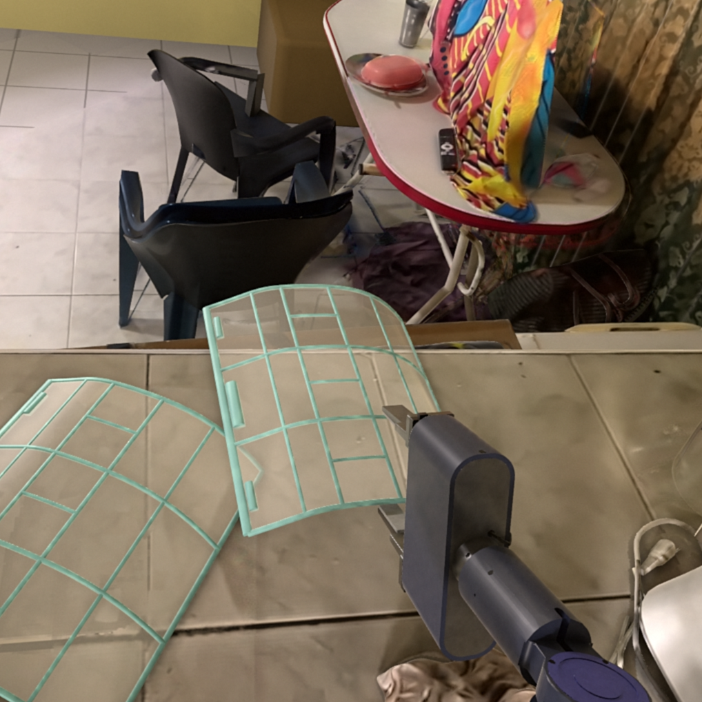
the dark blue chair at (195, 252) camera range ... 6 feet
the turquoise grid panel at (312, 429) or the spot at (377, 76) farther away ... The spot at (377, 76)
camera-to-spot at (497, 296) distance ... 7 feet
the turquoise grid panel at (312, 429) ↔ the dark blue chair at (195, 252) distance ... 4 feet
